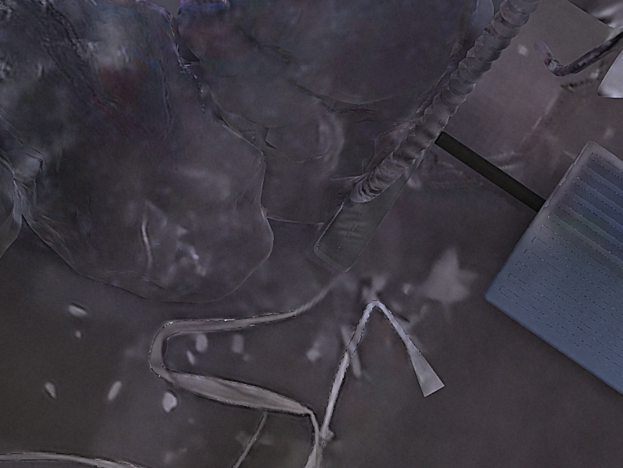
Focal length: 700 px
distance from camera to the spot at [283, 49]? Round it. Approx. 48 cm.
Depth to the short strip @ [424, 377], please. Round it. Approx. 77 cm.
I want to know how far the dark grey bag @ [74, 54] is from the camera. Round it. Approx. 48 cm.
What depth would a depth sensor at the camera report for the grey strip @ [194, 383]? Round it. Approx. 74 cm.
